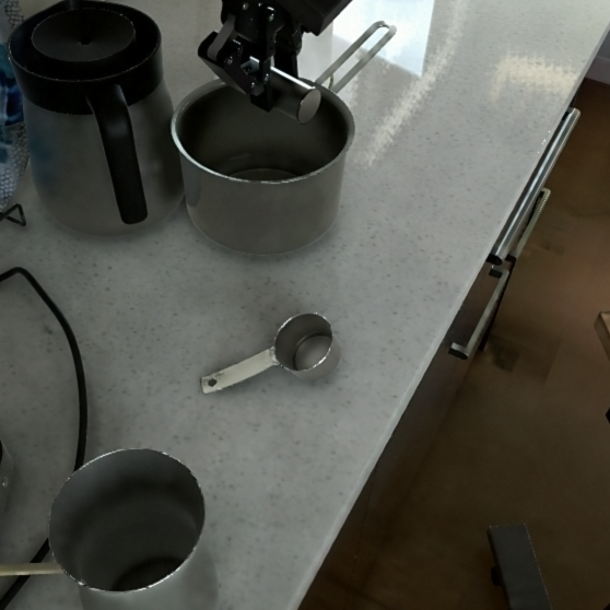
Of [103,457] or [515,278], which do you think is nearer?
[103,457]

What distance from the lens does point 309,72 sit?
866mm

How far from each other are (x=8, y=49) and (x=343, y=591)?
32.01 inches

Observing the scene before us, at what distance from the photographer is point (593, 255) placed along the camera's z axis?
2.070 meters

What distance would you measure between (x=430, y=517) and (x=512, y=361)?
1.576 feet

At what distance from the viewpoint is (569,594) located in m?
1.442

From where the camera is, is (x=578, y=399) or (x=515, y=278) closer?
(x=578, y=399)

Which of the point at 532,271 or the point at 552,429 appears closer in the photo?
the point at 552,429

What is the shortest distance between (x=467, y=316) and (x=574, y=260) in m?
1.078

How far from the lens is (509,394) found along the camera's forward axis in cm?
175.2

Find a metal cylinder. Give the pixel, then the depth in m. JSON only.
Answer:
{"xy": [294, 92], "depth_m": 0.649}

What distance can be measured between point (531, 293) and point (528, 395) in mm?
331

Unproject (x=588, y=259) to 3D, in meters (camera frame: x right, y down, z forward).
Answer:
(0.778, -0.123, 2.058)

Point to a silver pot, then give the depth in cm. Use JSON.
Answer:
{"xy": [278, 207], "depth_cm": 67.7}

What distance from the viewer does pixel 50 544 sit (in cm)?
37.3

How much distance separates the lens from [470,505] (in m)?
1.559

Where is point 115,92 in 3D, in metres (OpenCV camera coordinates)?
(-0.157, -0.176, 0.623)

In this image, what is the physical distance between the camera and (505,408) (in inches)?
67.90

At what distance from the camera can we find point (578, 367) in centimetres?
181.1
